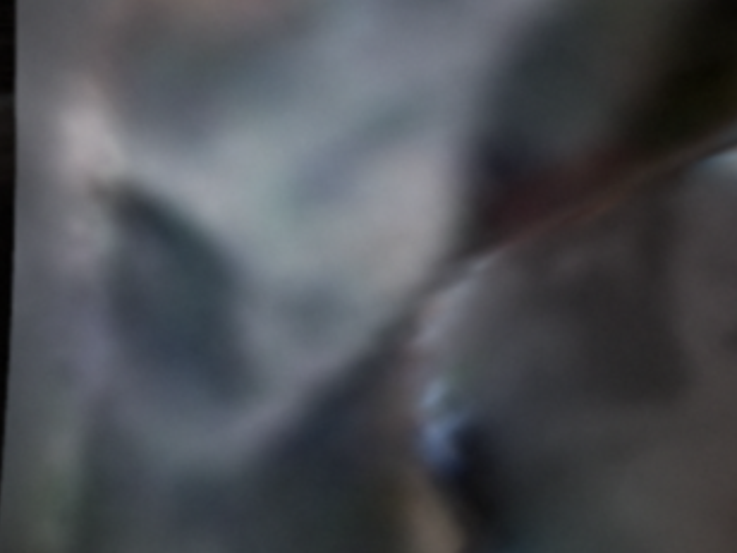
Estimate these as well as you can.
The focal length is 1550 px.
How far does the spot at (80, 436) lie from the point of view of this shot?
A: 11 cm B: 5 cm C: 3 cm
A: 11 cm
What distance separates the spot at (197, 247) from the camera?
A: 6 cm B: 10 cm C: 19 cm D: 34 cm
B: 10 cm
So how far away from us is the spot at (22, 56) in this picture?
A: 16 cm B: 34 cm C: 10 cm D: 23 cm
C: 10 cm
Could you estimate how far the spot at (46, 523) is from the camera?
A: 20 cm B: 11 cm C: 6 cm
B: 11 cm
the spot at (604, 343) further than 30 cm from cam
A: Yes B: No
B: No
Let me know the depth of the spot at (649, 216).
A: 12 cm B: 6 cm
A: 12 cm
